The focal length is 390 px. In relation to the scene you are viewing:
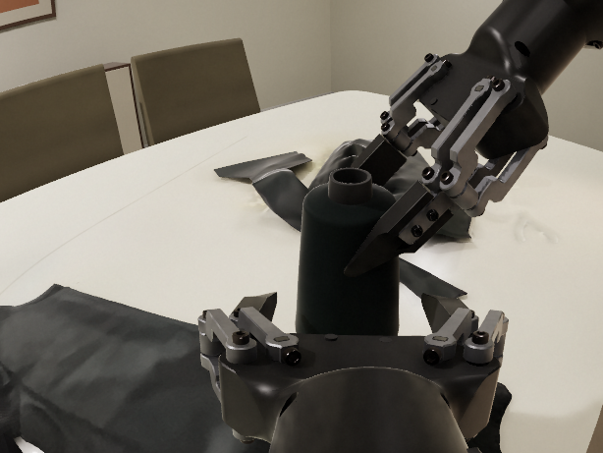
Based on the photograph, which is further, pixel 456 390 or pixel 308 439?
pixel 456 390

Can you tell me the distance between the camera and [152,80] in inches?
47.72

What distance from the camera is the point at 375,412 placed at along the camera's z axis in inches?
2.82

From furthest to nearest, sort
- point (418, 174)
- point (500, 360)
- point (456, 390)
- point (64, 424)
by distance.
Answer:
point (418, 174), point (64, 424), point (500, 360), point (456, 390)

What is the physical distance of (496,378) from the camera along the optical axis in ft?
0.362

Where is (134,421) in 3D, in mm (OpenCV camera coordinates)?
(-158, 185, 319)

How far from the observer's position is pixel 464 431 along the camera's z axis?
0.103 m

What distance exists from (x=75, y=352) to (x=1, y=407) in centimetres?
11.3

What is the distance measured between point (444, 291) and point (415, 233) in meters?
0.322

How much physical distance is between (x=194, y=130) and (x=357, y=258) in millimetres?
1252

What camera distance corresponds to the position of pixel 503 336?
14.9cm

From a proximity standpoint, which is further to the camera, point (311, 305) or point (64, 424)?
point (64, 424)

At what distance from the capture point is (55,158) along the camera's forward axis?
1027mm

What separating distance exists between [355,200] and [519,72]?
0.102 meters

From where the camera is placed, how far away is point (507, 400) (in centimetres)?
31.9

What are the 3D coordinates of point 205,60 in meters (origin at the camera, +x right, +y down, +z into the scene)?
(-0.359, -0.611, 1.341)

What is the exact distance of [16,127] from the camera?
3.082 feet

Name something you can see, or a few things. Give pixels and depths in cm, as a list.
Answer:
- dark fabric strip [273,178]: 63.0 cm
